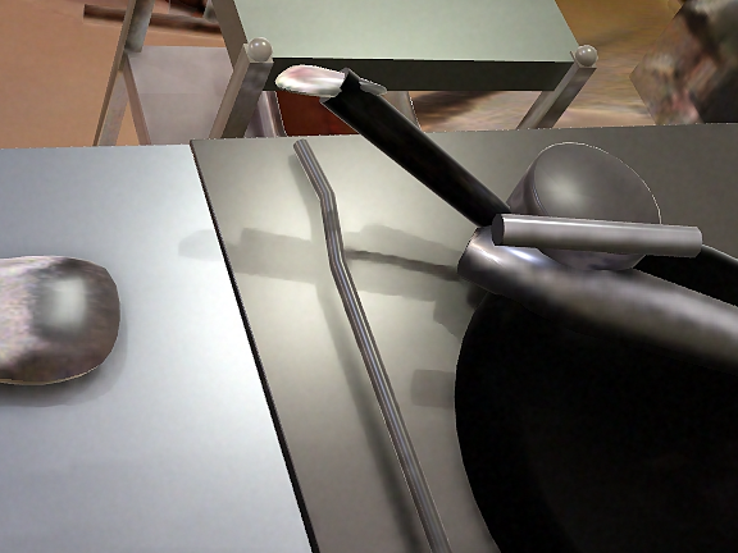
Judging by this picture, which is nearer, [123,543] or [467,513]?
[123,543]

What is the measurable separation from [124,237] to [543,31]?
607mm

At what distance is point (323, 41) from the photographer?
1.143 meters

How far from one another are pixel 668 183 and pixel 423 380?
16.92 inches

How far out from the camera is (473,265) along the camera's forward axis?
3.224 feet

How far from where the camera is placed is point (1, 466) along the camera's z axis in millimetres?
766

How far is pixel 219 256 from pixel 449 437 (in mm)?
246

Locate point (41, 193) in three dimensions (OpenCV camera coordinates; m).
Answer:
(-0.272, -0.069, 0.907)

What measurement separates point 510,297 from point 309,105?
615mm

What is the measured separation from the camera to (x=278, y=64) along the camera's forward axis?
111.6 centimetres

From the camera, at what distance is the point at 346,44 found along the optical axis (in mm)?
1154

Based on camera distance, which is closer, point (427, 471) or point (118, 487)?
point (118, 487)

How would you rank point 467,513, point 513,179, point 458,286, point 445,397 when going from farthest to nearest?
point 513,179 > point 458,286 > point 445,397 > point 467,513

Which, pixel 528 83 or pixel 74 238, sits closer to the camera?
pixel 74 238

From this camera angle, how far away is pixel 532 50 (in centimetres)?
125.8

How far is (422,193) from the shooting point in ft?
3.520

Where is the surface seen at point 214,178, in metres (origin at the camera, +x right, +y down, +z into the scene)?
(-0.140, -0.089, 0.992)

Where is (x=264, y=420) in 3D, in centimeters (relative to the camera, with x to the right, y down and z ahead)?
(-8.2, 11.3, 86.2)

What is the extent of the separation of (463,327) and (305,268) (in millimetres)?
153

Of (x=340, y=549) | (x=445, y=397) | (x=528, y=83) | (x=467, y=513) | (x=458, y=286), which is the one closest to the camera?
(x=340, y=549)

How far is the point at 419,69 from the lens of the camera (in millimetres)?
1196

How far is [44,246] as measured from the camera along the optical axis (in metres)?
0.880

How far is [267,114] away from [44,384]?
28.90 inches
